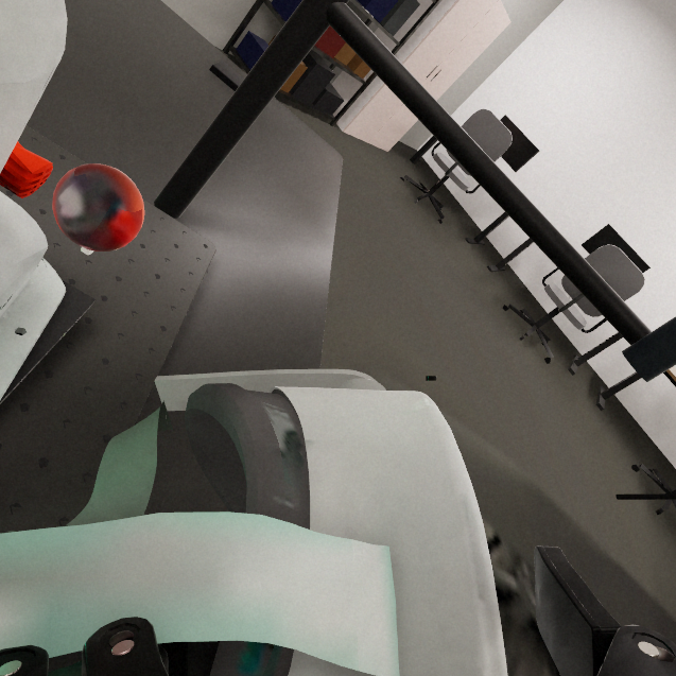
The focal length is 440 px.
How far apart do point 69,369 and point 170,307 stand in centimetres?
10.4

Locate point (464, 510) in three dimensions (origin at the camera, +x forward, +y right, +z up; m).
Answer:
(0.148, 0.041, -0.052)

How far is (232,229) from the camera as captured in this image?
582 millimetres

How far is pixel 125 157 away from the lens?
0.520 meters

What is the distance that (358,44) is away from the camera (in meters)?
0.361

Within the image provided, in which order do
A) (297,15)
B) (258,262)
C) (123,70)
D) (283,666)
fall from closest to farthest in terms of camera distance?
1. (283,666)
2. (297,15)
3. (258,262)
4. (123,70)

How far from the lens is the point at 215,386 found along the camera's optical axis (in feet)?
0.659

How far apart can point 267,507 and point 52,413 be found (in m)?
0.225

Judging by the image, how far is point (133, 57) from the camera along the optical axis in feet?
2.158

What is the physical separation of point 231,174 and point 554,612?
66.2 cm

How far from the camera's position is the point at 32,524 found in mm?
283

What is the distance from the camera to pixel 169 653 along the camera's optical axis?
11.4 cm

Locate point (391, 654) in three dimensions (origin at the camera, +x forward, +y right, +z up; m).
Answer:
(0.127, 0.015, -0.076)

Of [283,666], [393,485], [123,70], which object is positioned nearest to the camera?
[283,666]

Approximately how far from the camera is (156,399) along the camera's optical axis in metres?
0.387

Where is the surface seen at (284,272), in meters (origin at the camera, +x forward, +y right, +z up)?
(0.607, -0.069, 0.097)

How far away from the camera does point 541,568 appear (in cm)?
12.6

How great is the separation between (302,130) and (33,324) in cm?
84.9

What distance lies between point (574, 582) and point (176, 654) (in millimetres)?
92

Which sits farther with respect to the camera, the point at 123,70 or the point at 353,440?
the point at 123,70

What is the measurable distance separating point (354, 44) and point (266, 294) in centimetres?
30.1

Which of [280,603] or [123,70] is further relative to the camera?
[123,70]

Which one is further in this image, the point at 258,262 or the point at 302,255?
the point at 302,255
